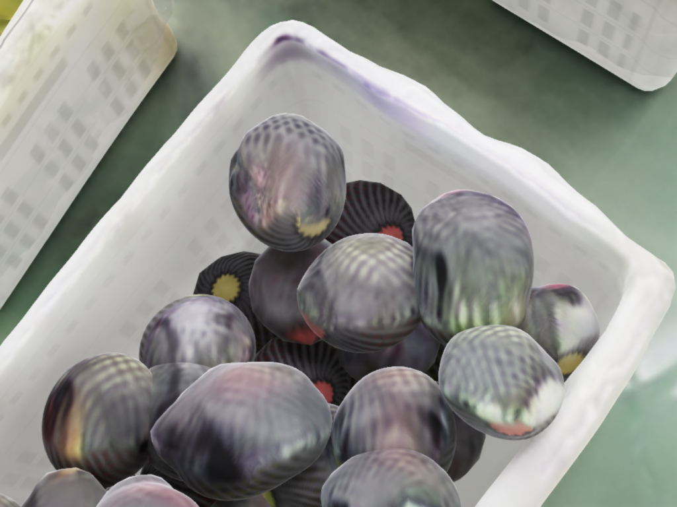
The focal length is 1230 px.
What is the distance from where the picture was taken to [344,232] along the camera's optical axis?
98.1 cm

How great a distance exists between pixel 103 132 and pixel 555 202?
0.485m

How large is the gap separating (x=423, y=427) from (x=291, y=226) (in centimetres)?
17.0

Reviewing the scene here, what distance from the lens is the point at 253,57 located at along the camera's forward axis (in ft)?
2.891

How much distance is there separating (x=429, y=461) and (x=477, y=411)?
0.056 meters

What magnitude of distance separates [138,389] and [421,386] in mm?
204

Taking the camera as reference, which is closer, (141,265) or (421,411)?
(421,411)

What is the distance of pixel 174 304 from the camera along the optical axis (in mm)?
931

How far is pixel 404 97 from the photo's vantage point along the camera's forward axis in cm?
86.7

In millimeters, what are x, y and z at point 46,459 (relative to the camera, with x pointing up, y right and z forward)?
(-171, -243, 1019)

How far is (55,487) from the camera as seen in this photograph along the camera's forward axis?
0.850 metres

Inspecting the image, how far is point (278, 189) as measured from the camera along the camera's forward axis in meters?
0.865

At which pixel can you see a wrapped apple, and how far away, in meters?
(478, 228), 0.837 meters

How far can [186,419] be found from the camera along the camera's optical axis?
2.755 feet

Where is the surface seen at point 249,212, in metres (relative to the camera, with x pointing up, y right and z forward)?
(0.030, -0.064, 0.887)

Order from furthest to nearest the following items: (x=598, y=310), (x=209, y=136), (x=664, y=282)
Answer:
(x=598, y=310) → (x=209, y=136) → (x=664, y=282)

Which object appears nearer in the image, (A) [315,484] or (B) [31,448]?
(A) [315,484]

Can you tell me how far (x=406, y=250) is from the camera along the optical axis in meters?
0.878
